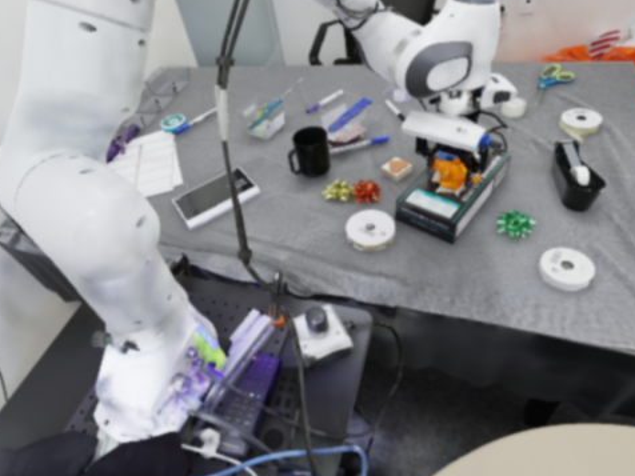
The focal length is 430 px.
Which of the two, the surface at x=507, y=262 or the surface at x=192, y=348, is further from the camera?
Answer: The surface at x=507, y=262.
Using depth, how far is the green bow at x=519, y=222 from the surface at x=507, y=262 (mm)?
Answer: 85 millimetres.
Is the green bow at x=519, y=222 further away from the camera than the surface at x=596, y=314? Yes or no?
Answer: Yes.
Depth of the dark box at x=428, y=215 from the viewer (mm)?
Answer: 864 millimetres.
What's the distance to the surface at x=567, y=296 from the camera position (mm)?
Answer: 765 millimetres.
